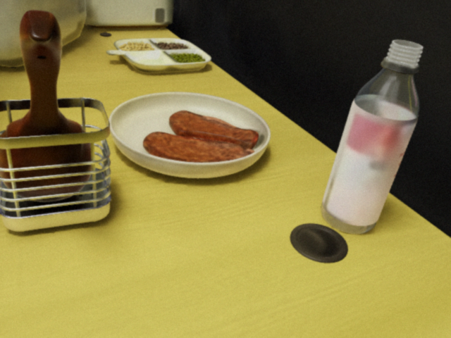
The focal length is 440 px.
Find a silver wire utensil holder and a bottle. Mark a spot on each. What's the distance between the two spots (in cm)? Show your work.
Silver wire utensil holder: pixel (27, 215), depth ≈ 38.4 cm
Bottle: pixel (378, 155), depth ≈ 40.1 cm
Gap in the image plane ≈ 32.0 cm
Depth gap = 40.1 - 38.4 = 1.7 cm
Distance = √(gap in the image plane² + depth gap²) = √(32.0² + 1.7²) = 32.0 cm
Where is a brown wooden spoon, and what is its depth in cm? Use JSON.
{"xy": [41, 37], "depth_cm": 25.6}
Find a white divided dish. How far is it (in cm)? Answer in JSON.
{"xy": [158, 63], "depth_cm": 83.8}
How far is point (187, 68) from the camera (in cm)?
81.3
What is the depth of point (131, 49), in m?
0.85
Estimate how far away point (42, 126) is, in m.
0.35
